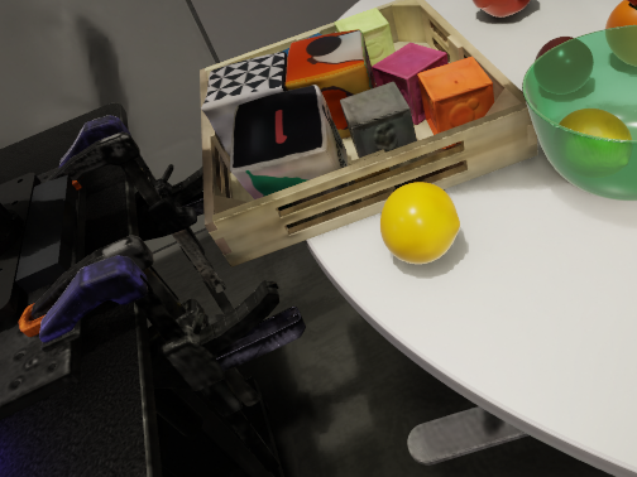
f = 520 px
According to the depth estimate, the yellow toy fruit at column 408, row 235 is 36 cm from the camera.
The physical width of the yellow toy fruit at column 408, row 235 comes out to 6 cm.
